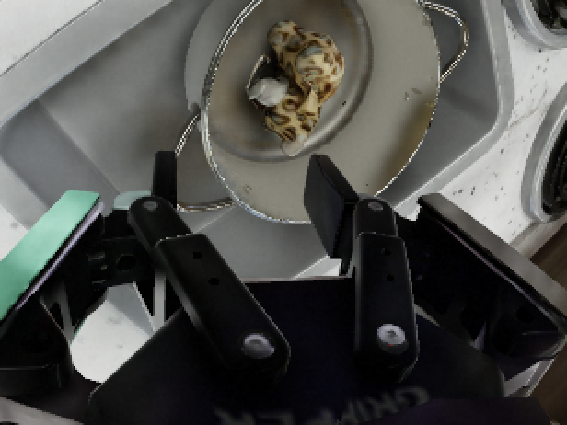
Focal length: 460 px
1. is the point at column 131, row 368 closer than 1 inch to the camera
no
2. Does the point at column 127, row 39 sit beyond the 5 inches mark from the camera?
yes
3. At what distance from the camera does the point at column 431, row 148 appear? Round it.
about 11 inches
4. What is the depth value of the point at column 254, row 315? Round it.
about 3 inches
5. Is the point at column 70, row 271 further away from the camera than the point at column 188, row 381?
yes
